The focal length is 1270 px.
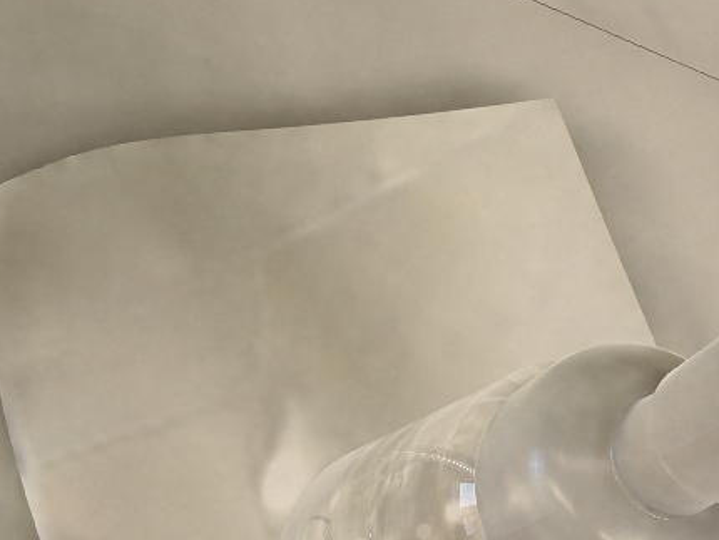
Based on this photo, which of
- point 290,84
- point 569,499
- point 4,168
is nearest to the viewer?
point 569,499

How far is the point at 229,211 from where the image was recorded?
0.32 m

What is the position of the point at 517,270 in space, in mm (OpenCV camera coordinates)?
(41, 0, 333)

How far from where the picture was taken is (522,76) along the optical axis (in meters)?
0.38

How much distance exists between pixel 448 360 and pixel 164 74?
11.0 cm

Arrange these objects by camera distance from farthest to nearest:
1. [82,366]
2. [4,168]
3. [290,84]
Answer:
[290,84]
[4,168]
[82,366]

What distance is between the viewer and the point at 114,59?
348mm

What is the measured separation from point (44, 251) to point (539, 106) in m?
0.14

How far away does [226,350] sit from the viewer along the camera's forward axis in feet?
1.04

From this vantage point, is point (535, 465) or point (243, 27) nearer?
point (535, 465)

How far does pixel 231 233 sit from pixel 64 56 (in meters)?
0.07

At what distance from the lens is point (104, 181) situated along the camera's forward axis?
1.019 ft

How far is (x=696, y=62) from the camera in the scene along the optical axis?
0.39m

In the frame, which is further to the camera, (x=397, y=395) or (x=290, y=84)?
(x=290, y=84)

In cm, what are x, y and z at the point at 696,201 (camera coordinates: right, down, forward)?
(9.8, -2.0, 37.5)

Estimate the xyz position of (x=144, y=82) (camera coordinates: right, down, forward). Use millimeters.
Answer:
(-58, -51, 347)

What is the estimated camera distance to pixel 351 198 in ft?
1.10

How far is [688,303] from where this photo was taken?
361 mm

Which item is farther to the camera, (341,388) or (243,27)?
(243,27)

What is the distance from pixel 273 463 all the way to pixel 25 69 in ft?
0.41

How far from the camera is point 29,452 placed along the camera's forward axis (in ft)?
0.97

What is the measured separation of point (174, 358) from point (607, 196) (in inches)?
5.36

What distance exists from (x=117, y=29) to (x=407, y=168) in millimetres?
89
